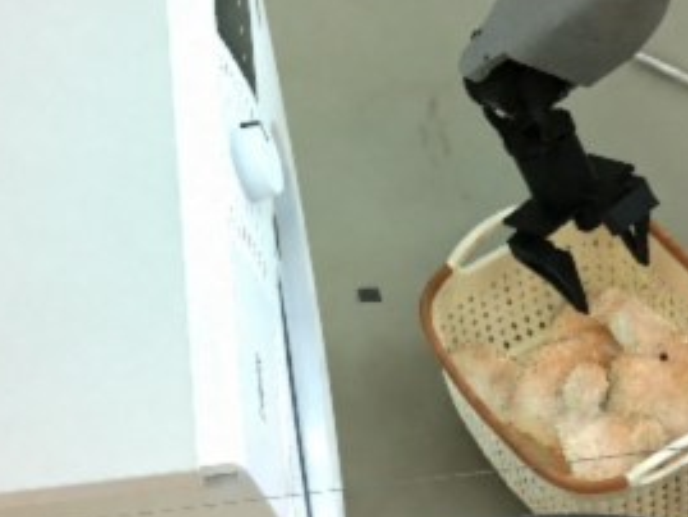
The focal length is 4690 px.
**Distance of the spot at (318, 93) from the lens?**
Roughly 4.40 metres

**The spot at (193, 410): less than 7 metres from camera? (yes/no)**
Yes

**The spot at (267, 441) vs the spot at (515, 257), which is nearer the lens?**
The spot at (267, 441)

**Based on this photo, what's the distance between the spot at (267, 441) and the spot at (318, 93)?**
Roughly 1.27 metres

**What's the straight distance from the spot at (571, 67) over to the spot at (193, 410)?**
Roughly 0.85 metres

